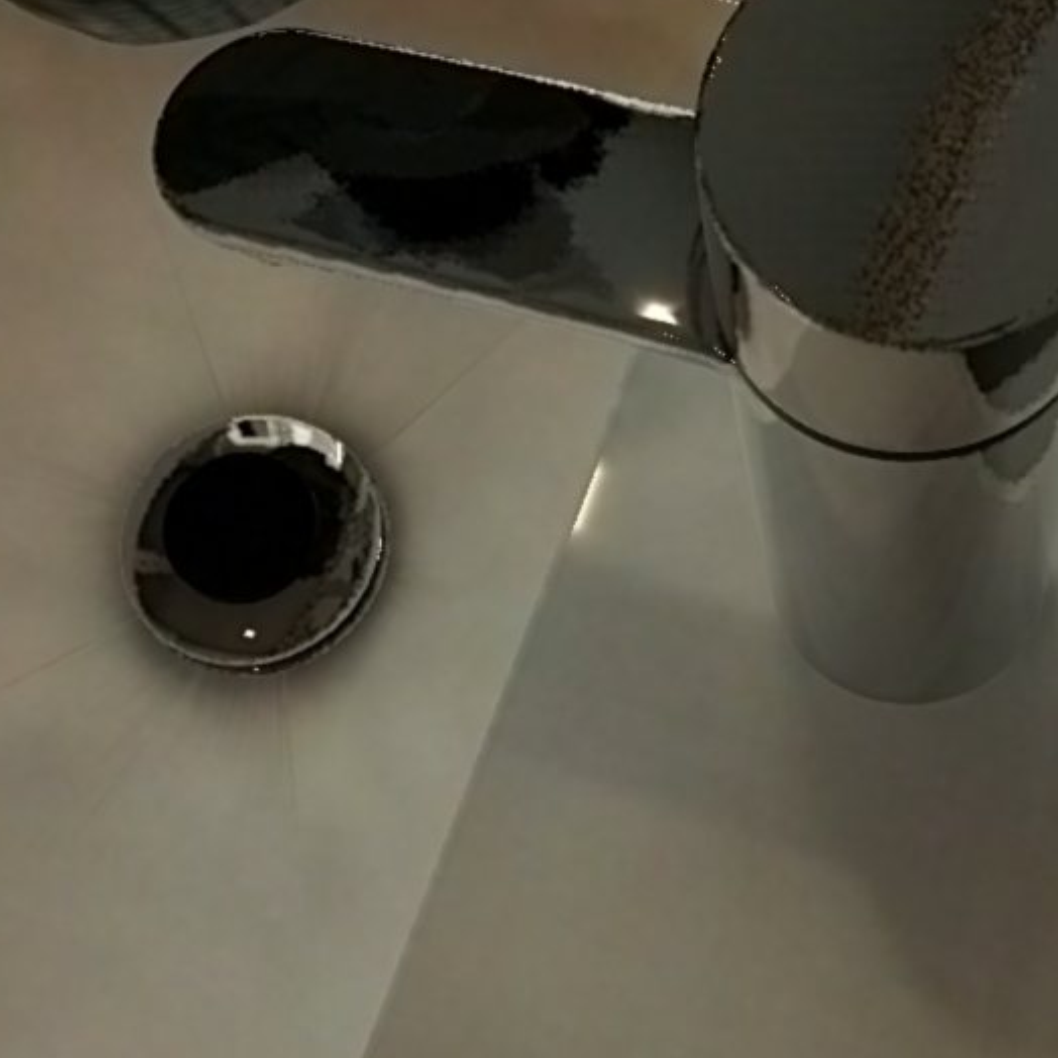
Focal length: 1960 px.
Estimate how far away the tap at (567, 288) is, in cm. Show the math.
Actual size ≈ 14.6 cm
Edges: (185, 75), (1053, 559)
Size in pixels = √((1053 - 185)² + (559 - 75)²) = 994 px
Distance = focal length · actual size / size in pixels = 1960 · 14.6 / 994 = 28.8 cm
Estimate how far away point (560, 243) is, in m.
0.264
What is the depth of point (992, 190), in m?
0.222
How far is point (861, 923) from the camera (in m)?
0.341
